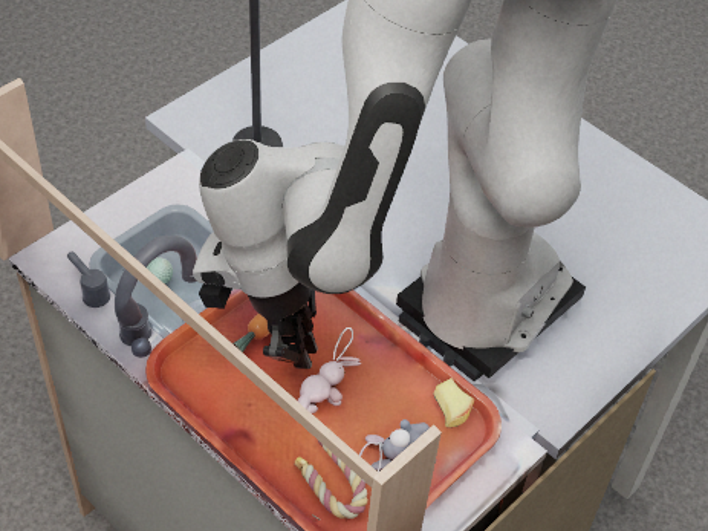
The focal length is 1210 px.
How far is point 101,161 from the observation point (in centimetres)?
286.4

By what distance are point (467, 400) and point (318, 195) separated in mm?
417

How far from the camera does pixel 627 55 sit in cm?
320.8

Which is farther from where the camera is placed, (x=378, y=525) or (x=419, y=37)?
(x=378, y=525)

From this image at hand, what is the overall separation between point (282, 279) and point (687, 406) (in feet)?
4.559

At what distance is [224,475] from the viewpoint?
1578 mm

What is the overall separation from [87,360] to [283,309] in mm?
448

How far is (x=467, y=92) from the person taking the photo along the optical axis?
1.381 m

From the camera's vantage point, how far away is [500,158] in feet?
4.295

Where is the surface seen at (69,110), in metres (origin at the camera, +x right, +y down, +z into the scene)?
(-0.691, -0.375, 2.968)

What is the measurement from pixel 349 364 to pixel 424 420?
0.122 meters

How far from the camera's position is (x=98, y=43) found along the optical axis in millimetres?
3132

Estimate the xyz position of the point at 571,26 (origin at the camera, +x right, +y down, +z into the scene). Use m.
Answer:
(0.218, -0.240, 1.218)

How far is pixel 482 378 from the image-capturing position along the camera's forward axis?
1.616 metres

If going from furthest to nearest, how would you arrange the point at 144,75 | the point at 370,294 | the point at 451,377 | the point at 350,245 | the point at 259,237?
1. the point at 144,75
2. the point at 370,294
3. the point at 451,377
4. the point at 259,237
5. the point at 350,245

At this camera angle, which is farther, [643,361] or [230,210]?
[643,361]

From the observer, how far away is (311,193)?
4.181ft
